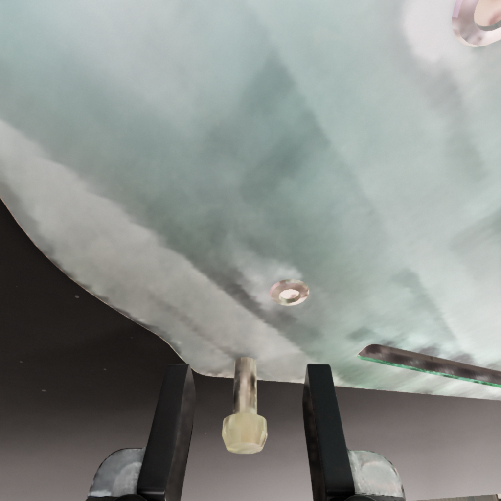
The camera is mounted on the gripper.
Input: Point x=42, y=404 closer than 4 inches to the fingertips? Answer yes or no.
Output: no
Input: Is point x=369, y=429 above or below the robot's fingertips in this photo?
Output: below
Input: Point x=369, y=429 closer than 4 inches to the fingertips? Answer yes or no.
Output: no
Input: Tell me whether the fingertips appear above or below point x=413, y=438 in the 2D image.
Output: above
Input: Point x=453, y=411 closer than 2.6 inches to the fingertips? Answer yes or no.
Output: no
